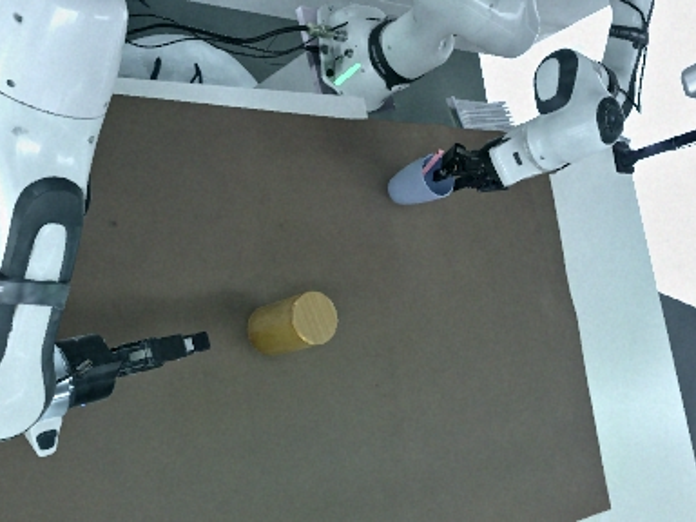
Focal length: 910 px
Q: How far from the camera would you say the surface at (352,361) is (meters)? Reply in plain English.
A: Its depth is about 1.54 metres.
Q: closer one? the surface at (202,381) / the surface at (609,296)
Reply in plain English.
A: The surface at (202,381), by the look of it.
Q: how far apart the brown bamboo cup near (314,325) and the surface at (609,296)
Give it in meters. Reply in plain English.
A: Straight line: 0.91 metres.
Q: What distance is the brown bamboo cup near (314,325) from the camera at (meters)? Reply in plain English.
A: The depth is 1.34 metres.
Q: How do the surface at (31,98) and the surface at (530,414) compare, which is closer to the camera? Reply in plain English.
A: The surface at (31,98) is the nearer one.
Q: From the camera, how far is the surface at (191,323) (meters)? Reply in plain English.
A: The surface at (191,323) sits about 1.37 metres away.
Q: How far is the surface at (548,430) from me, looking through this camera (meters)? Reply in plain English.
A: The camera is 1.79 metres from the surface at (548,430).
